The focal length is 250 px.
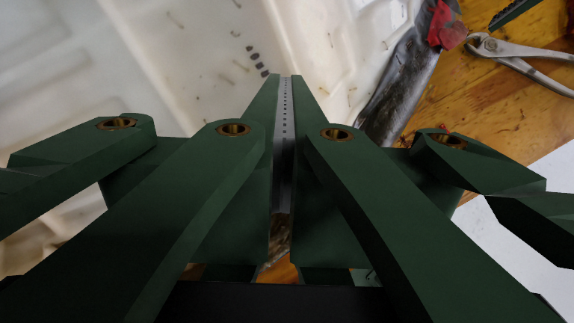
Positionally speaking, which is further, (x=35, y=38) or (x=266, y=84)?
(x=35, y=38)

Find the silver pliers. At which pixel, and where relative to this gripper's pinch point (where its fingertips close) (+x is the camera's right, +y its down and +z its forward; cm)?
[513, 56], offset (26.0, -9.2, 17.3)

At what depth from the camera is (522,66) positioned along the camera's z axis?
292 millimetres

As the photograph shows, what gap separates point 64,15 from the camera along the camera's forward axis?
0.381ft

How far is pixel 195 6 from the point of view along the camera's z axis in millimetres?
120

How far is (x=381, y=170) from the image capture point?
1.36 inches

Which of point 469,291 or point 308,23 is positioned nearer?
point 469,291

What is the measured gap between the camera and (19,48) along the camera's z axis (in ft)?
0.408

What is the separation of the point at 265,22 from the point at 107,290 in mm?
128

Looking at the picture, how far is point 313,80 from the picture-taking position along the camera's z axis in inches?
5.66

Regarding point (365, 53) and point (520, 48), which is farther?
point (520, 48)

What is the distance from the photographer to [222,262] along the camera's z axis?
5.3cm

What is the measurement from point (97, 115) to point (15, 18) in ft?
0.168

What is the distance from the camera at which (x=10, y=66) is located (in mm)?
127

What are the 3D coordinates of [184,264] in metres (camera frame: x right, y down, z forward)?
(-0.010, 0.010, 0.024)

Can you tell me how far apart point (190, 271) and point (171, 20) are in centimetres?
16.0

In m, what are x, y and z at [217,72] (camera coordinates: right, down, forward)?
(-0.036, -0.047, 0.133)

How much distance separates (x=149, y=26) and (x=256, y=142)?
117 mm
